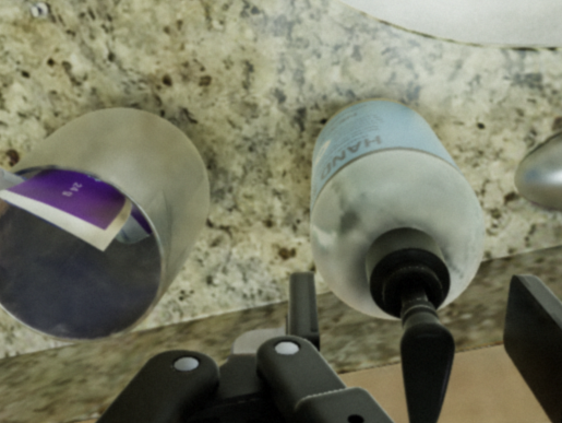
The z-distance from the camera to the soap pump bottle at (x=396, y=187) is 21.1 centimeters.
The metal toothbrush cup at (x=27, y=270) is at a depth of 28.1 centimeters.
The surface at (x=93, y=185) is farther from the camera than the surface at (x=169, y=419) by 13.7 centimeters.
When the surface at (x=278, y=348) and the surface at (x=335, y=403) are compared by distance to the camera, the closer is the surface at (x=335, y=403).
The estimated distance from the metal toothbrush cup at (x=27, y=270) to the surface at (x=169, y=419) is 20.7 centimeters.
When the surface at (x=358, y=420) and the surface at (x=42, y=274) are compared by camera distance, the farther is the surface at (x=42, y=274).
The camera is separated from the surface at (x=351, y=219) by 21.4 centimeters.
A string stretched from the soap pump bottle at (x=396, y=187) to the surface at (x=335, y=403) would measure 12.7 centimeters.
